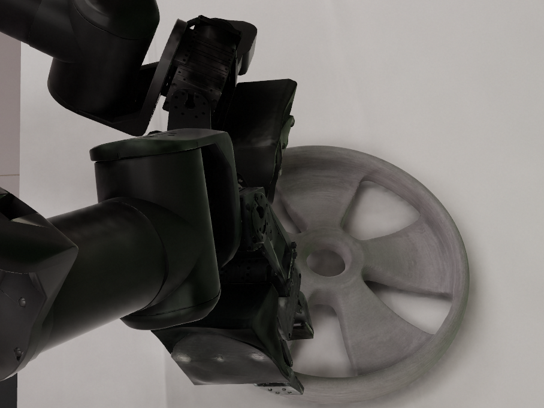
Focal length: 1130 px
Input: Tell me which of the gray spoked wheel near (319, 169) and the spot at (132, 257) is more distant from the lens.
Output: The gray spoked wheel near (319, 169)
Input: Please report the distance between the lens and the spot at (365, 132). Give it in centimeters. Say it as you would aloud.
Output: One hundred thirty centimetres
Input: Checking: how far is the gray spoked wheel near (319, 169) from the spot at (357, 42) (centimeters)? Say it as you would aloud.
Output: Twenty-two centimetres
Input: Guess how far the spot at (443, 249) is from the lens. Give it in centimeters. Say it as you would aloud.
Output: One hundred eighteen centimetres
